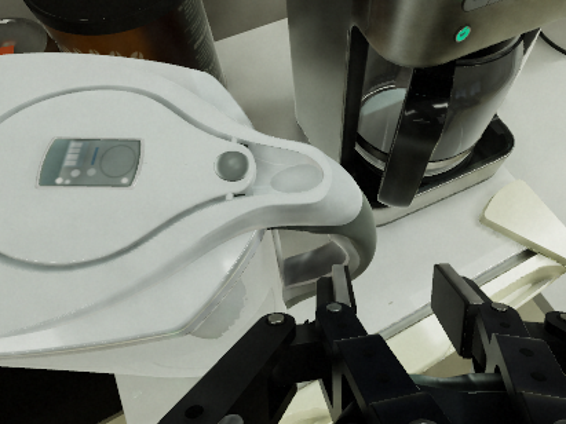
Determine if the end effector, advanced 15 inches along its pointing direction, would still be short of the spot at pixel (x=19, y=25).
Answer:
No.
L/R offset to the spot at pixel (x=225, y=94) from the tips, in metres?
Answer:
Should be 0.08 metres left.
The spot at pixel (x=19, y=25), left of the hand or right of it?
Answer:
Left, that's it.
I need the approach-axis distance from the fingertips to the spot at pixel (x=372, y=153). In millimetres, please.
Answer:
About 221 millimetres.
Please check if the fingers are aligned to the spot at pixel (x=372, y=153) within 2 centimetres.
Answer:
No.
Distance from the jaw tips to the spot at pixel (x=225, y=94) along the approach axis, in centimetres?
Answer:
I'd say 3 centimetres.
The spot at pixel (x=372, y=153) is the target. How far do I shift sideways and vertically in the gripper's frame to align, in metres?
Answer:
Shift 0.02 metres right and 0.04 metres up.
